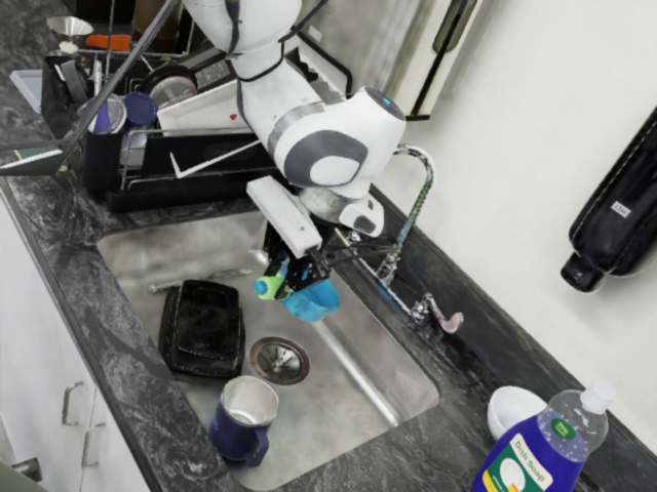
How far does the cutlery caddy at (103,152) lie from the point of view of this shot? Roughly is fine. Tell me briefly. Estimated at 100 cm.
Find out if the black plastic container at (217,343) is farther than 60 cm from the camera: Yes.
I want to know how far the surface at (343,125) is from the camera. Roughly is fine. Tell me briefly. Roughly 74 cm from the viewpoint.
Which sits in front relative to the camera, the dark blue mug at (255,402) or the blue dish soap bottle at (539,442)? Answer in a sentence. It looks like the blue dish soap bottle is nearer.
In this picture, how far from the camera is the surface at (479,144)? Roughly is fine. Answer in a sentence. The camera is 104 cm from the surface at (479,144).
